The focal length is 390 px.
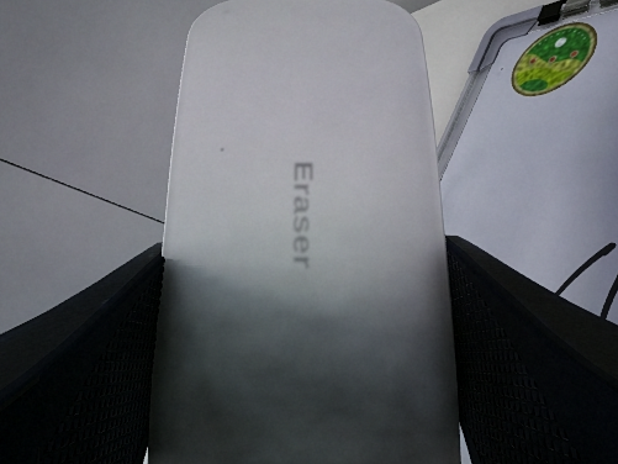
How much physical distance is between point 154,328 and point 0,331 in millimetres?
764

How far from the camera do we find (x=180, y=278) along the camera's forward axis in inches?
3.16

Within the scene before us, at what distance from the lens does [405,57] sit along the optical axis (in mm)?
96

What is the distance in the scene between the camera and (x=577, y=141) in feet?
0.77

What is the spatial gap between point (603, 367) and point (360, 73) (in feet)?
0.25

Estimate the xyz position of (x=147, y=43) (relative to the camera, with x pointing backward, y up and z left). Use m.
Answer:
(-0.542, 0.258, 0.222)

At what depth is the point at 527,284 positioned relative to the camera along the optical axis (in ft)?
0.21

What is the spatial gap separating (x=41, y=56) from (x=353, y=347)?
0.61 m

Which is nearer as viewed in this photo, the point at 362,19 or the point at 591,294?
the point at 362,19

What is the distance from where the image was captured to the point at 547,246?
226 mm

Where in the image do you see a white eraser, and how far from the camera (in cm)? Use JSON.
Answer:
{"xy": [294, 317], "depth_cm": 7.7}

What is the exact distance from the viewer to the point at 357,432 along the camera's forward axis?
0.242ft

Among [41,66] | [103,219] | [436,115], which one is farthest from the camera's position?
[103,219]

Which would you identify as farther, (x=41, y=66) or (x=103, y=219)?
(x=103, y=219)

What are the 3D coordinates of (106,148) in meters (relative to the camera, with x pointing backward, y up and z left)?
(-0.584, 0.123, 0.299)

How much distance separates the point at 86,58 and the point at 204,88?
549 mm

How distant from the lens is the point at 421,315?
7.8 centimetres

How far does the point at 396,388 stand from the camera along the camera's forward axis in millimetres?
75
